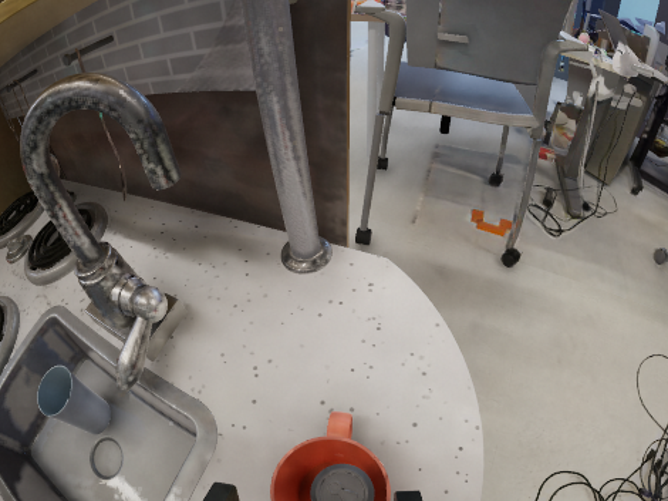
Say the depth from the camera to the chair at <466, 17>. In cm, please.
52.7 cm

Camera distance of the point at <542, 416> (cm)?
64.9 cm

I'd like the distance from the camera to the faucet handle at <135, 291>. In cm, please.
20.8 cm

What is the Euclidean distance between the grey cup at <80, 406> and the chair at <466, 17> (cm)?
81.9 cm

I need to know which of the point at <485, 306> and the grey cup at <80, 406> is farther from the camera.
the point at <485, 306>

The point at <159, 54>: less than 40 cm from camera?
yes

